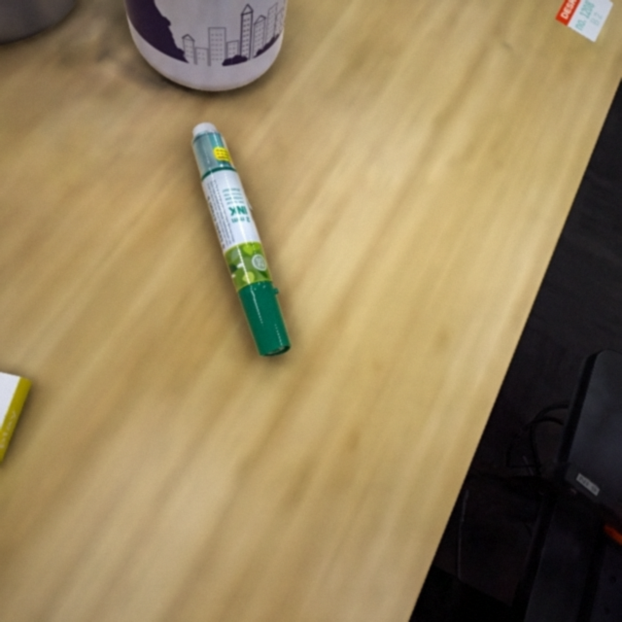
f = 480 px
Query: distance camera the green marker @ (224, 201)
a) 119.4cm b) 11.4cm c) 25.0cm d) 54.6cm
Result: c
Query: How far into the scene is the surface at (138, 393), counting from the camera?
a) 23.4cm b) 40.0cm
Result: a
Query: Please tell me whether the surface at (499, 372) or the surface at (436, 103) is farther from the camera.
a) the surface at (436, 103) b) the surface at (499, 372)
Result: a
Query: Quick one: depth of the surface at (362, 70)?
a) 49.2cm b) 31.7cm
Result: b
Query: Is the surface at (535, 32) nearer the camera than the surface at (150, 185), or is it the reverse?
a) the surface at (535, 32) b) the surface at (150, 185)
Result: b
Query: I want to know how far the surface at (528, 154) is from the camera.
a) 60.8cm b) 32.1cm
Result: b
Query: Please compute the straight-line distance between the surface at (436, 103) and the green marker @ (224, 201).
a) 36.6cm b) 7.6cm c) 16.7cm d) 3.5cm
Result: c
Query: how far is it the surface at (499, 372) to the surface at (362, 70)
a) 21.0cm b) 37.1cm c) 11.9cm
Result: a
